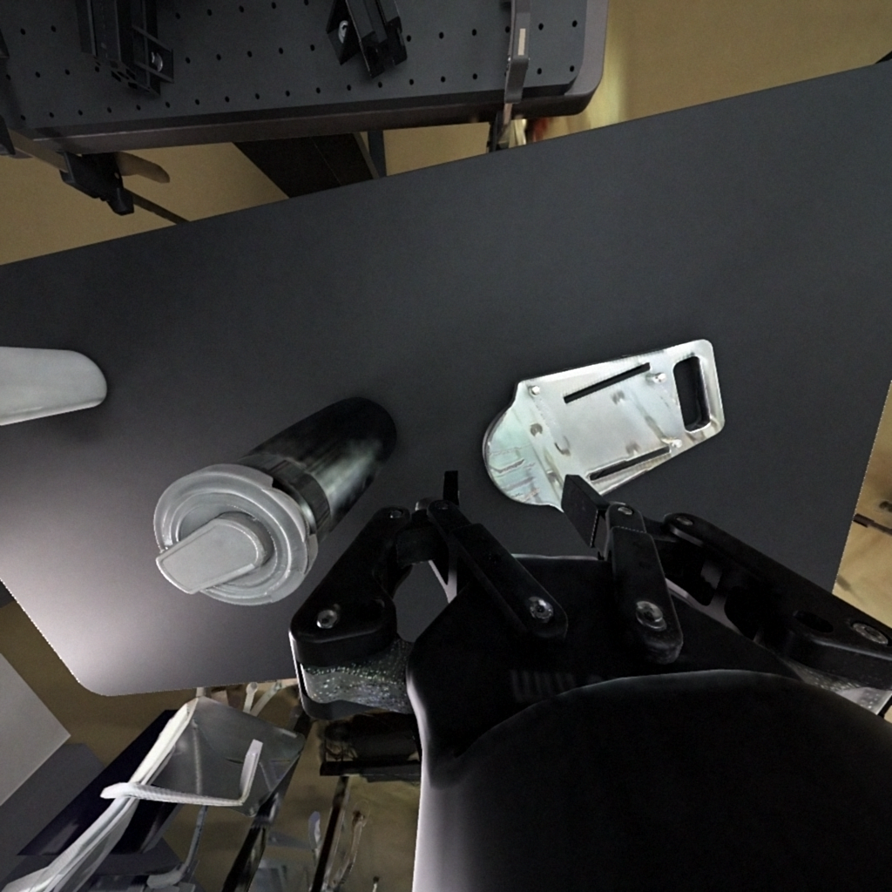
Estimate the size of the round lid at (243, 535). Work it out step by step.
Real span ≈ 8.9 cm
Opposite edges: (154, 514), (316, 553)
Span in the image = √((316 - 154)² + (553 - 514)²) = 167 px
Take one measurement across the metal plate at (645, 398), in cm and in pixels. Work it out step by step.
Real span ≈ 28.1 cm
Opposite edges: (484, 458), (721, 404)
Span in the image = √((721 - 484)² + (458 - 404)²) = 243 px
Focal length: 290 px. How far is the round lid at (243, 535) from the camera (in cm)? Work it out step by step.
Distance = focal length · real span / span in the image = 290 · 8.9 / 167 = 15.5 cm
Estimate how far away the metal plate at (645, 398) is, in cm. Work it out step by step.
Distance = focal length · real span / span in the image = 290 · 28.1 / 243 = 33.5 cm
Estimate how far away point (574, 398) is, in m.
0.35
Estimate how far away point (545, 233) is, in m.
0.31
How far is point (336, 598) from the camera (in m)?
0.07
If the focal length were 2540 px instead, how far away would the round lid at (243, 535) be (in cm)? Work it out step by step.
Distance = focal length · real span / span in the image = 2540 · 8.9 / 167 = 135.4 cm
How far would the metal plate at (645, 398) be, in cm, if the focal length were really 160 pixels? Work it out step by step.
Distance = focal length · real span / span in the image = 160 · 28.1 / 243 = 18.5 cm
